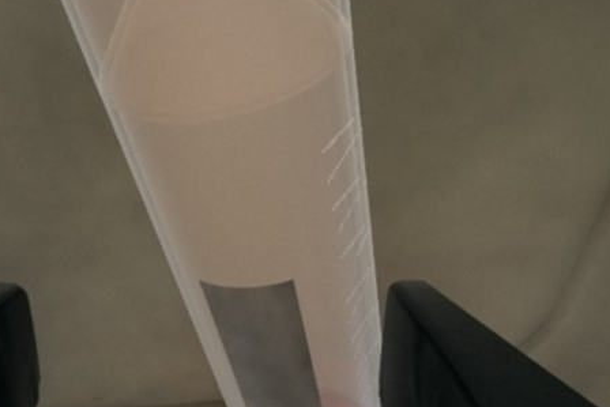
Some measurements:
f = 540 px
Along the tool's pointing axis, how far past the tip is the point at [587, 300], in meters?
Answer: About 0.028 m.
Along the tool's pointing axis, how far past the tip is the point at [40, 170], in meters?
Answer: About 0.013 m.
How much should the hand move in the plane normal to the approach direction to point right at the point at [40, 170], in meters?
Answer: The gripper should go 0.028 m to the left and 0.025 m up.
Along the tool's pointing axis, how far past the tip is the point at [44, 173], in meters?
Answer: About 0.013 m.
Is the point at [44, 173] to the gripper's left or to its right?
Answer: Left, that's it.
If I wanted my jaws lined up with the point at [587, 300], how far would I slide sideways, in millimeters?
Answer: About 77 mm to the right, I think.
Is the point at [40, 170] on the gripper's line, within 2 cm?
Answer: No.
